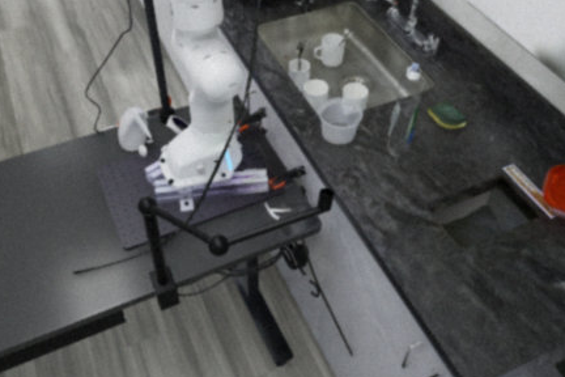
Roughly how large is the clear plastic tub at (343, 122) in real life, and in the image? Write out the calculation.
Physical size ≈ 12.8 cm
Opposite edges: (340, 98), (340, 143)
Apparent size = 143 − 98 = 45 px
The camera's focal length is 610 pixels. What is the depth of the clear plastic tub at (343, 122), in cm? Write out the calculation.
Distance = focal length × physical size / apparent size = 610 × 12.8 / 45 = 173.5 cm
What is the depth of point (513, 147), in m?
1.632
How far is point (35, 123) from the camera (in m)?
2.938
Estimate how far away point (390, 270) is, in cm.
136.0
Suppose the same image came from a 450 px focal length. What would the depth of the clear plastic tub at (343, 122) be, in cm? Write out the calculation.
Distance = focal length × physical size / apparent size = 450 × 12.8 / 45 = 128.0 cm
